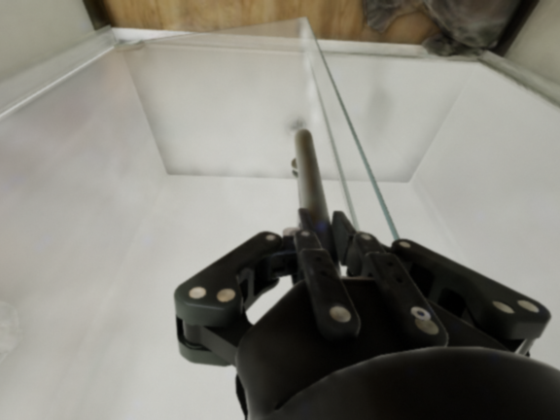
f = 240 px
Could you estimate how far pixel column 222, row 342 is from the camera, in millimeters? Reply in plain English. Pixel column 222, row 342 is at a depth of 77 mm.
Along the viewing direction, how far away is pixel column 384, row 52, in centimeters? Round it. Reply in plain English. In camera coordinates, pixel column 384, row 52 has a depth of 102 cm.
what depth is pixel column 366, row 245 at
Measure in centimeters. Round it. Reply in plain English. The camera is separated from pixel column 366, row 245 by 12 cm.
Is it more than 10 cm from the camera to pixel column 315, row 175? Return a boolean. true
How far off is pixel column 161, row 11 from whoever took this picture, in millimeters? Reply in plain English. In camera coordinates, pixel column 161, row 11 has a depth of 929 mm.
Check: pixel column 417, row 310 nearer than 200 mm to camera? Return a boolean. true
